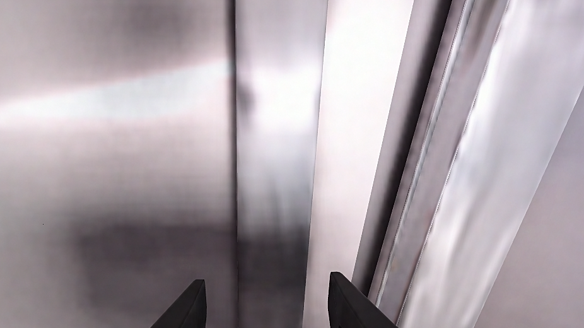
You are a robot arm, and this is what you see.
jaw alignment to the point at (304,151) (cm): 1.1 to the right; 4.4 up
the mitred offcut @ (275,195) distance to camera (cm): 10.6
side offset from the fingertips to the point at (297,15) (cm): 0.7 to the right
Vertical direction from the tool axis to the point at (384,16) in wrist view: up
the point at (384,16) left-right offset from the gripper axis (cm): 3.3 to the right
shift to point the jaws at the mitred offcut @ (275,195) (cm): 0.3 to the right; 3.0 up
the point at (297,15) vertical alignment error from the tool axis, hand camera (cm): 8.2 up
